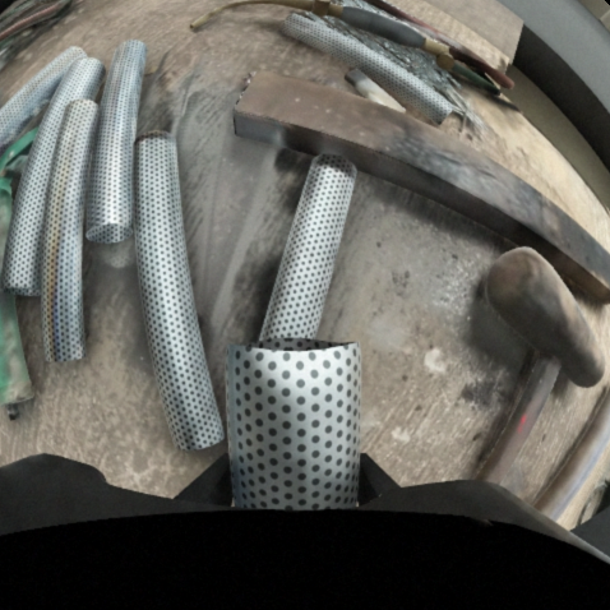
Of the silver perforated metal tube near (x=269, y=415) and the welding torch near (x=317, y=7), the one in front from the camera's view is the silver perforated metal tube.
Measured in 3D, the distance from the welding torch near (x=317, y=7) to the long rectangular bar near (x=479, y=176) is 0.291 meters.
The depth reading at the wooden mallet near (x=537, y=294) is 0.203 meters.
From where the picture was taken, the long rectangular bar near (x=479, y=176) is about 0.245 meters away.
